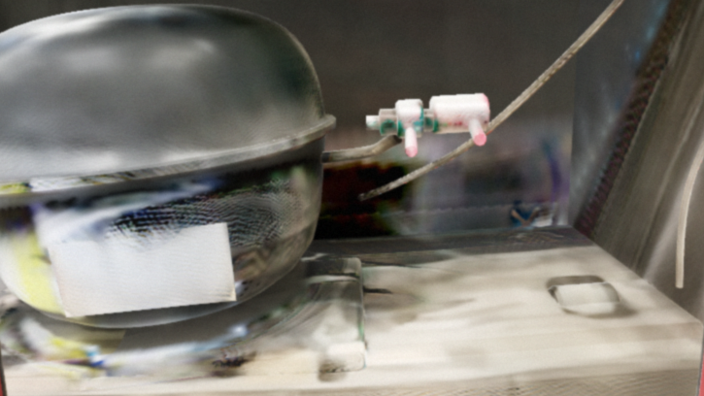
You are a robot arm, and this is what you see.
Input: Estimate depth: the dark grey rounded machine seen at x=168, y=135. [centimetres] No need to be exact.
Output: I'd estimate 21 cm.
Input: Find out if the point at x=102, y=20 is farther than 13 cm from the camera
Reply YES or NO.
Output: YES
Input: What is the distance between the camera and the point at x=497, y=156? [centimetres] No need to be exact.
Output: It's 42 cm away.
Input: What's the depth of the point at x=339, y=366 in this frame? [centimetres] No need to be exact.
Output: 25 cm.
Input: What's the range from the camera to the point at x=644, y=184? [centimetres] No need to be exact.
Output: Depth: 31 cm.
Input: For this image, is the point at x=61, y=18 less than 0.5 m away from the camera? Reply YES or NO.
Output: YES
